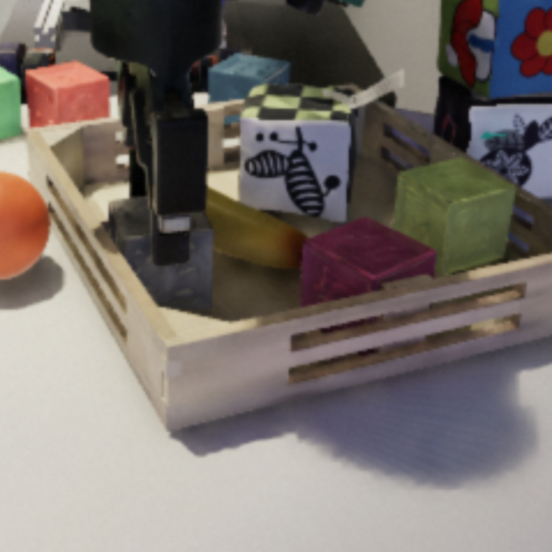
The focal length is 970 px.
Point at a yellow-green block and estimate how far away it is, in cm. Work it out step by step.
Position in the image: (472, 222)
Opposite edges: (395, 210), (509, 221)
Size in pixels = √((509 − 395)² + (221 − 210)²) = 115 px
Physical size ≈ 7.3 cm
Distance from the camera = focal length × physical size / size in pixels = 970 × 7.3 / 115 = 61.6 cm
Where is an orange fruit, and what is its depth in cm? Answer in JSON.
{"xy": [1, 243], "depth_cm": 59.0}
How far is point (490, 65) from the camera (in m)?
0.683
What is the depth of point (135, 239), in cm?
56.1
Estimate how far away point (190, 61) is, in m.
0.519
